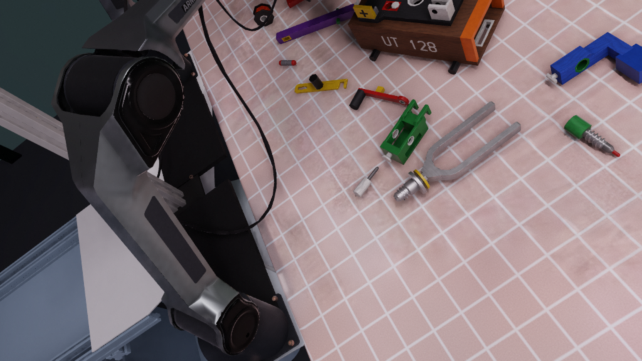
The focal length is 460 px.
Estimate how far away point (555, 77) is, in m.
0.604
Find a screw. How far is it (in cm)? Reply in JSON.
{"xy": [575, 129], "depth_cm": 56.1}
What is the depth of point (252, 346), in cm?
57.4
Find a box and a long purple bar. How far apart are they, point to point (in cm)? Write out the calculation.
Box: pixel (436, 42), depth ≈ 66.7 cm
Long purple bar: pixel (307, 25), depth ≈ 85.4 cm
Offset in the image plane ≈ 21.0 cm
Depth offset = 85.4 − 66.7 = 18.7 cm
Total distance = √(offset in the image plane² + depth offset²) = √(21.0² + 18.7²) = 28.1 cm
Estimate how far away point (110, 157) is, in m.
0.373
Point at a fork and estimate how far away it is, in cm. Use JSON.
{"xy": [413, 184], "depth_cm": 61.6}
